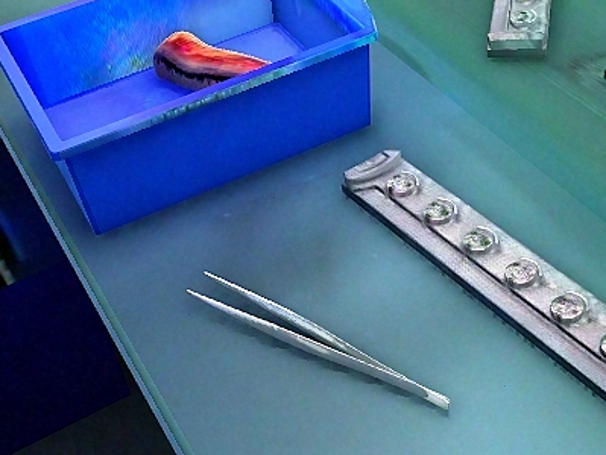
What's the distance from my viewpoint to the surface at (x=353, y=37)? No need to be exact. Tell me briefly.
Close to 0.60 meters.

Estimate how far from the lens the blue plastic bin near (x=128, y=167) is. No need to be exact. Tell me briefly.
Estimated at 0.59 meters.

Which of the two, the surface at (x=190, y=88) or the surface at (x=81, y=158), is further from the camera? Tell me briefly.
The more distant is the surface at (x=190, y=88).

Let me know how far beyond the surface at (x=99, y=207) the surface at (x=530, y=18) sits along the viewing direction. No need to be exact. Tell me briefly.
Just about 0.10 meters.

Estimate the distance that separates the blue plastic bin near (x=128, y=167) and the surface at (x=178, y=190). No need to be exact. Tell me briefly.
0.04 meters

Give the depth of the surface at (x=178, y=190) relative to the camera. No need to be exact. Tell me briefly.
It's roughly 0.61 meters from the lens.

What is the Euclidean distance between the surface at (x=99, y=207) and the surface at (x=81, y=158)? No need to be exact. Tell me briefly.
That's roughly 0.04 meters.

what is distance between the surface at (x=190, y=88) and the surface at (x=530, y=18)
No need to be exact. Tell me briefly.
I'd say 0.23 meters.

